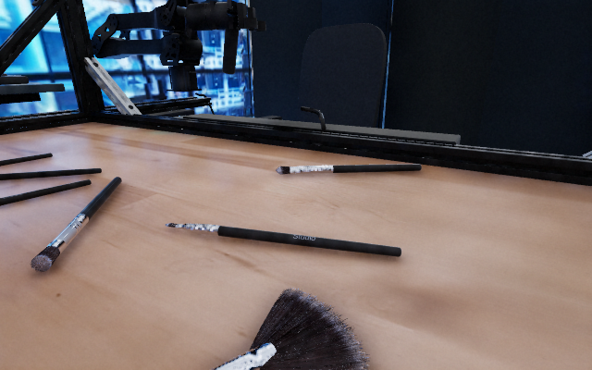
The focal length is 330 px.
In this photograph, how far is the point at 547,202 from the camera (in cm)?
23.8

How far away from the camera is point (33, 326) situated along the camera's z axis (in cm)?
12.9

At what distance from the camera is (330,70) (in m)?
1.563

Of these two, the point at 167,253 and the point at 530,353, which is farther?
the point at 167,253

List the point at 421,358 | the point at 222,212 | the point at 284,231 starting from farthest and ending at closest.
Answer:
the point at 222,212 → the point at 284,231 → the point at 421,358

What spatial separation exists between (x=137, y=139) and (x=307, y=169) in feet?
0.970

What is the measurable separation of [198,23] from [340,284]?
0.759 m

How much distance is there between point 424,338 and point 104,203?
0.233 meters

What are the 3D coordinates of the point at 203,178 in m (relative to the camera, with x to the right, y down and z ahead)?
(-0.086, -0.006, 0.300)

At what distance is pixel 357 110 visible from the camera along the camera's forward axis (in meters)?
1.493

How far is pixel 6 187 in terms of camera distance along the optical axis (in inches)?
11.14

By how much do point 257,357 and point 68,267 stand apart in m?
0.122

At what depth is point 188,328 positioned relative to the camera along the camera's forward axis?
12.7 cm

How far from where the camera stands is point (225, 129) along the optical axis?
455 mm

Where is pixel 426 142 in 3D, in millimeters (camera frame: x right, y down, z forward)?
(135, -43, 335)

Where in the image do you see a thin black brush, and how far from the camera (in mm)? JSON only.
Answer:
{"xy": [66, 186], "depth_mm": 271}

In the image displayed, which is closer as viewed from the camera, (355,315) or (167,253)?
(355,315)

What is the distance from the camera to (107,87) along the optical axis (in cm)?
58.2
